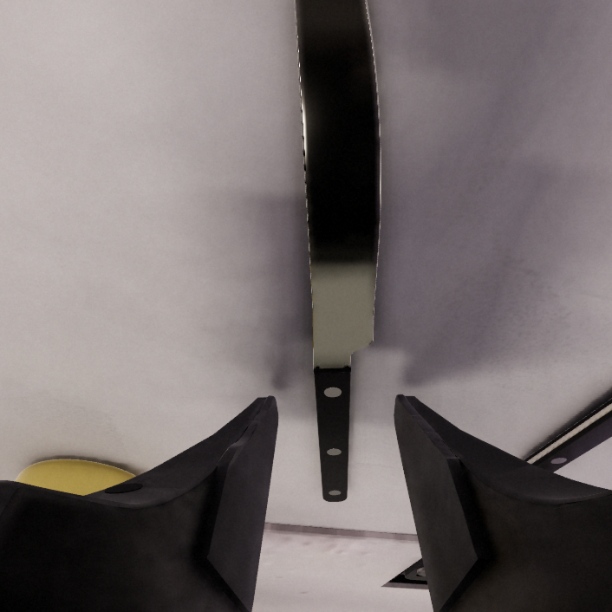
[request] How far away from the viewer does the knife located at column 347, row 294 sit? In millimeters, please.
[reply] 115 millimeters
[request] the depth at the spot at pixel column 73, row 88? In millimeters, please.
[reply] 84 millimeters
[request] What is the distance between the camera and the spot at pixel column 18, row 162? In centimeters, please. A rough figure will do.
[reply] 10 centimeters
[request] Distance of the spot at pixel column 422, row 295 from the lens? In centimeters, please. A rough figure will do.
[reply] 12 centimeters
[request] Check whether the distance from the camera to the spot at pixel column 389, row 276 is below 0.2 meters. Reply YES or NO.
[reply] YES
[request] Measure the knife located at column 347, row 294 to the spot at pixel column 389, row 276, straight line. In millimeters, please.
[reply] 13 millimeters
